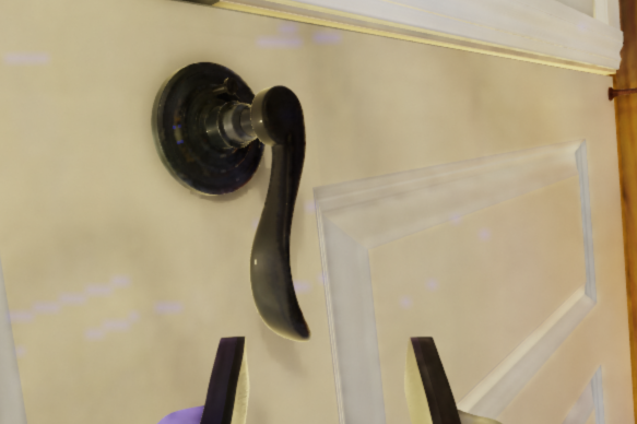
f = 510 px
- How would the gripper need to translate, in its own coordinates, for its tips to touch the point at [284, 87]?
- 0.7in left, 2.7in up, 3.7in forward.
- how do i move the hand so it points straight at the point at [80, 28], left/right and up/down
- 3.9in left, 3.6in up.
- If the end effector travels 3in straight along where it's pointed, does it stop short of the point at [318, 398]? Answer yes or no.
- Yes.
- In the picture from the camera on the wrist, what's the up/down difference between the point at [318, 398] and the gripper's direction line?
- 4.8in down.
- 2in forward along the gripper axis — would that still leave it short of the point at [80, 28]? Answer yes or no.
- Yes.
